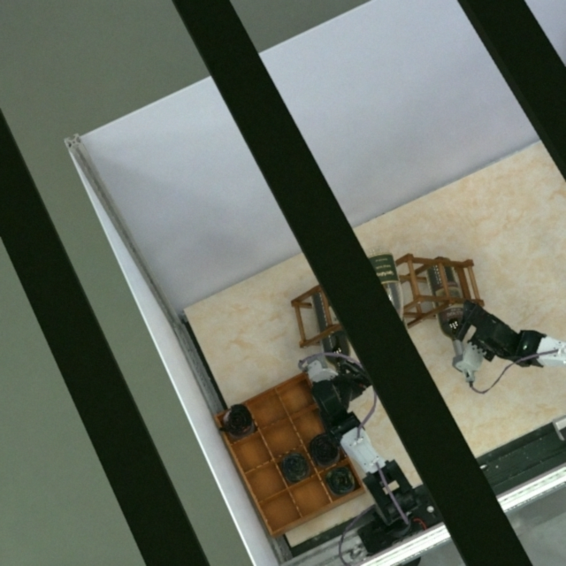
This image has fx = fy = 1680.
<question>Report the depth value at pixel <435, 150>. (Unit: feet)</question>
<answer>About 14.2 feet.</answer>
<question>For this image, determine the depth of the dark rolled tie seen at <302, 472>. (Unit: feet)</question>
<answer>Roughly 14.0 feet from the viewpoint.</answer>
<question>Between pixel <86, 167> and pixel <326, 553>, what's closest to the camera?</question>
<answer>pixel <86, 167></answer>
<question>Find the depth of the brown wooden wine rack seen at <412, 271>. (Unit: feet)</question>
<answer>Looks like 13.8 feet.</answer>
<question>From this vantage point, how far off is pixel <179, 139>? (Unit: feet)</question>
<answer>It's 12.0 feet away.</answer>
